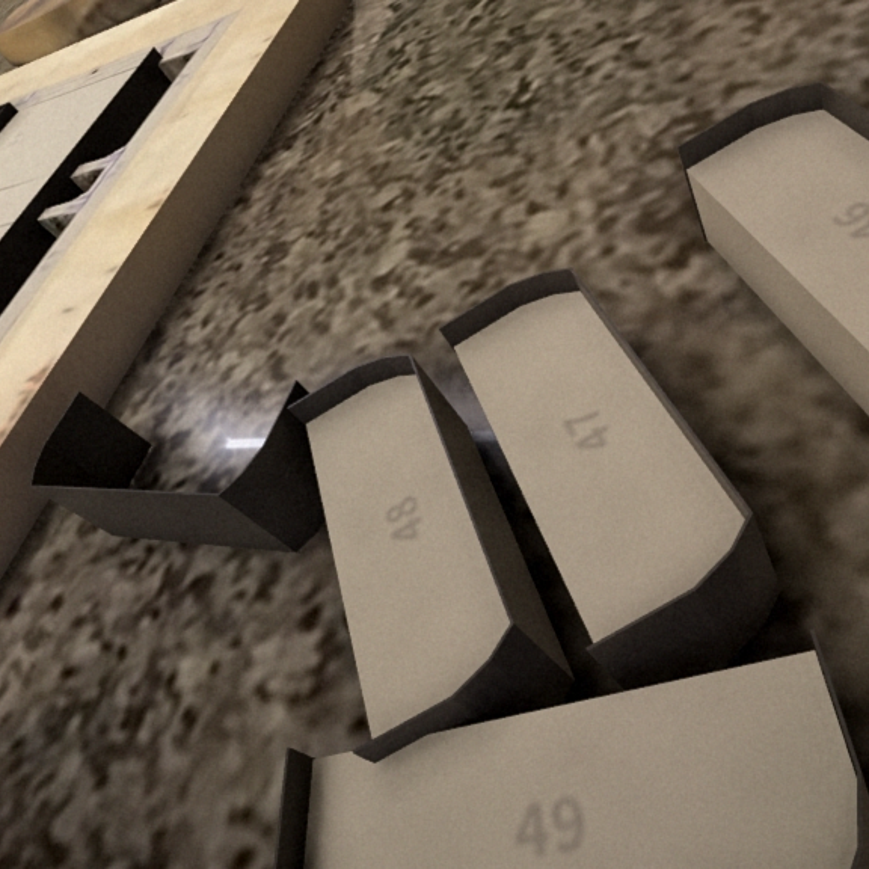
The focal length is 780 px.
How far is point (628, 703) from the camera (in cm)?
9.3
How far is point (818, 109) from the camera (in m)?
0.138
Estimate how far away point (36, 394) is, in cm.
20.1
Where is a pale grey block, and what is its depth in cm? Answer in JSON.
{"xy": [663, 595], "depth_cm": 9.9}
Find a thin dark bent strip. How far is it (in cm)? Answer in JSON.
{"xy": [266, 494], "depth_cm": 14.4}
